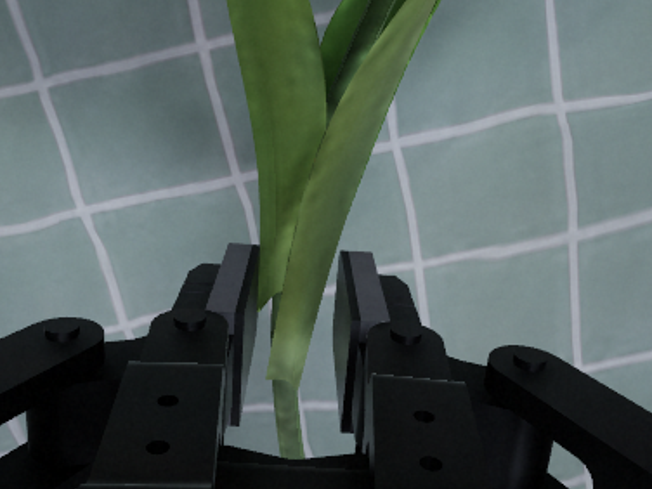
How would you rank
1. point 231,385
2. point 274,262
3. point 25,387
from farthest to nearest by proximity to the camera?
1. point 274,262
2. point 231,385
3. point 25,387

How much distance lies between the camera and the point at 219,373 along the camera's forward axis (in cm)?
9.3

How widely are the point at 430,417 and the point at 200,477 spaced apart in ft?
0.095

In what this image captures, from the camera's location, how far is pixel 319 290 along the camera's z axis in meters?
0.155

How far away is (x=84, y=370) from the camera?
106 millimetres

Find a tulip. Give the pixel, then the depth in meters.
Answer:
(328, 137), 0.137 meters

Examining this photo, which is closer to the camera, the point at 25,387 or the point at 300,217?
the point at 25,387

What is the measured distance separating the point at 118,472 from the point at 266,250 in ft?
0.268

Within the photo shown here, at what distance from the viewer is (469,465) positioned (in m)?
0.079

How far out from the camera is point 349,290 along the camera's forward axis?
136 mm

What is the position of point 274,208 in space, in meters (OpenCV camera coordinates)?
(-0.010, -0.007, 0.147)

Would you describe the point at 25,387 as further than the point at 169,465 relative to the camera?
Yes

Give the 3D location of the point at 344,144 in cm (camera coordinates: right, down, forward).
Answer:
(0.3, -1.9, 13.9)

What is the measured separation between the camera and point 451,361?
0.122 m

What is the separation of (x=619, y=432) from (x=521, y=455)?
1.8cm

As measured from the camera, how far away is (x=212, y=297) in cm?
12.8

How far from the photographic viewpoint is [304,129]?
13.9 cm
